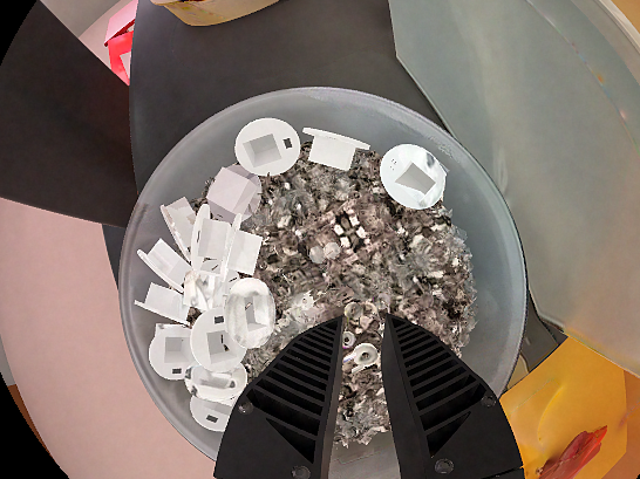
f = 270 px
Is the white disc at pixel <420, 190> at a distance of less than 20 cm from the tips of the gripper fingers? Yes.
